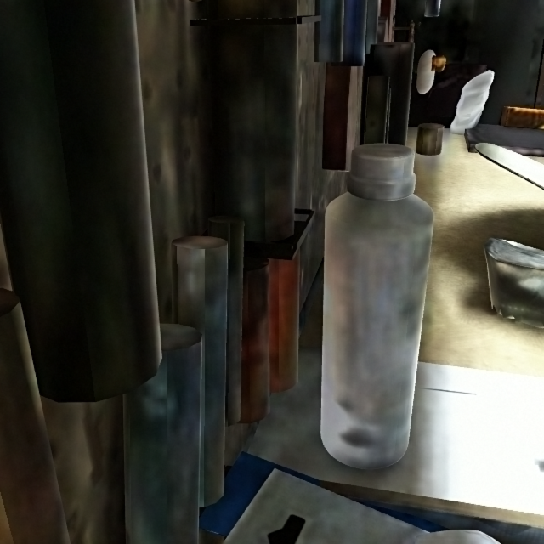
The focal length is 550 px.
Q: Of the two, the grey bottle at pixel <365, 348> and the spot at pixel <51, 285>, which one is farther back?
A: the grey bottle at pixel <365, 348>
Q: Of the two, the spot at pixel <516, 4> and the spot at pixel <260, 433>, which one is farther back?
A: the spot at pixel <516, 4>
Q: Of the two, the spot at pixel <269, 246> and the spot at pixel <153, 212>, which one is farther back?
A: the spot at pixel <269, 246>
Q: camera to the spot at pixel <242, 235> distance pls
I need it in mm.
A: 208 millimeters
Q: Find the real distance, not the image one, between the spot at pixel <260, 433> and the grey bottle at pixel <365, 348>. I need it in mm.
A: 102 millimeters
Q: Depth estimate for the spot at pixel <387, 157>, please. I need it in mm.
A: 237 millimeters
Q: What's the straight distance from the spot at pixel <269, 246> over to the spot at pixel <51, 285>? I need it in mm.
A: 130 millimeters
